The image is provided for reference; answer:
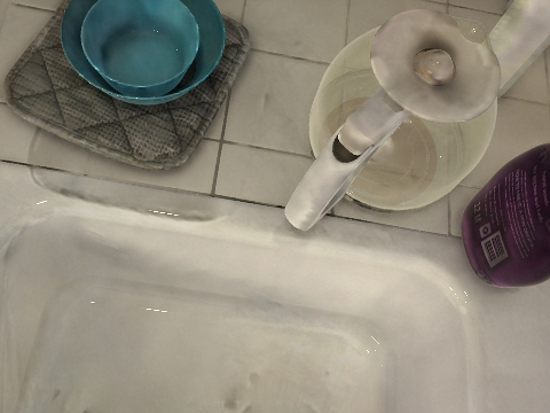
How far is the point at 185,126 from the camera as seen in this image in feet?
1.774

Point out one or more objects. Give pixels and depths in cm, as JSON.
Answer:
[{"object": "purple dish soap bottle", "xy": [542, 201], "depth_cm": 43.2}, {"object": "glass coffee pot", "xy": [390, 135], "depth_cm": 44.3}]

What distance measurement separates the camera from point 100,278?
66.0 centimetres

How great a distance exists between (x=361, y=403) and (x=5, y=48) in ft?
1.732

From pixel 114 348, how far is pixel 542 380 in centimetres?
43.2

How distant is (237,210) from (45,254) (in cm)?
19.4

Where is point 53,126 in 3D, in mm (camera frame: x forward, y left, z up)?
(517, 196, 70)

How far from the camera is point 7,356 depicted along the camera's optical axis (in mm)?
547

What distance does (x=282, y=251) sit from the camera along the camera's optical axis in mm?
539

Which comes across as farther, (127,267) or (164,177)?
(127,267)

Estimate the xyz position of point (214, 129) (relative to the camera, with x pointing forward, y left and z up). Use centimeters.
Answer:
(55.6, 5.7, 7.3)

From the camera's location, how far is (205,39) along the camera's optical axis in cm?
56.5

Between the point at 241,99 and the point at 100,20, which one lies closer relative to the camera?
the point at 100,20

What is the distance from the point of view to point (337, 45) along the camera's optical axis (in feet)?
2.030

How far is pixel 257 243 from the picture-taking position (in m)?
0.529

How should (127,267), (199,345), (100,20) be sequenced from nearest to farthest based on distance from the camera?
(100,20) → (127,267) → (199,345)

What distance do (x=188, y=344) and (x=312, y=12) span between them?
391mm

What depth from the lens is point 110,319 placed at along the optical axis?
66.4 cm
